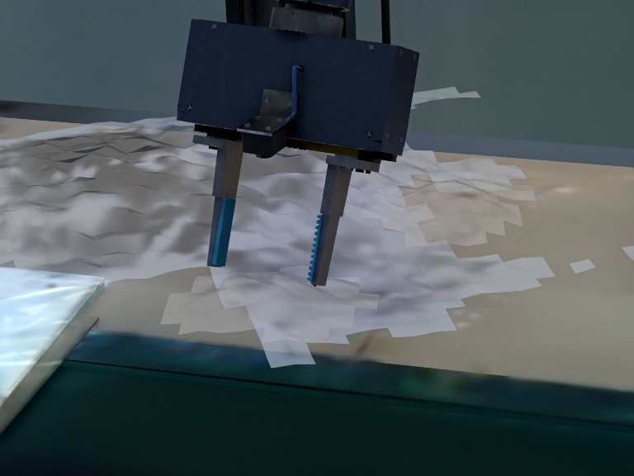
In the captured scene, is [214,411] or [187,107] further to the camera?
[187,107]

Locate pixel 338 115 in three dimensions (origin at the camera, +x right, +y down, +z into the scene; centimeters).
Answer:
(1.5, -8.4, 151.0)

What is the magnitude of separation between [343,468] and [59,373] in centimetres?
23.7

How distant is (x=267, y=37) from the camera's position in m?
1.535

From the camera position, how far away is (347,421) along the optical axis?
4.677ft

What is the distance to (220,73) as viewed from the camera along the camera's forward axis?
1.549 metres

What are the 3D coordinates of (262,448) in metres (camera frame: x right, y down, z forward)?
(-0.034, 0.134, 1.400)

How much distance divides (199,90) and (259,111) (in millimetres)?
50

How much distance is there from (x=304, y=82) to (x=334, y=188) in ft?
0.250

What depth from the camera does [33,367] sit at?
4.900 feet

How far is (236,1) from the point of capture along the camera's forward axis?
2431 millimetres

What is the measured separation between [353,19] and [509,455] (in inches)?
44.12

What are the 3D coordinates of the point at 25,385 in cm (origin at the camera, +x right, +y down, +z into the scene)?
(-19.6, 9.9, 147.3)

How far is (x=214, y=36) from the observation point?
1.552 metres

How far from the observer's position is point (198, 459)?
4.564 ft

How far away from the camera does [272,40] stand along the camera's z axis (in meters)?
1.533

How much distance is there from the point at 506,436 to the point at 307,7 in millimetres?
340

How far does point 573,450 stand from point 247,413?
21.6 centimetres

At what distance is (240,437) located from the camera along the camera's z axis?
141.3 centimetres

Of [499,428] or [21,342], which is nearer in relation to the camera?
[499,428]

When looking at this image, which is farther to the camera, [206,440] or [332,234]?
[332,234]
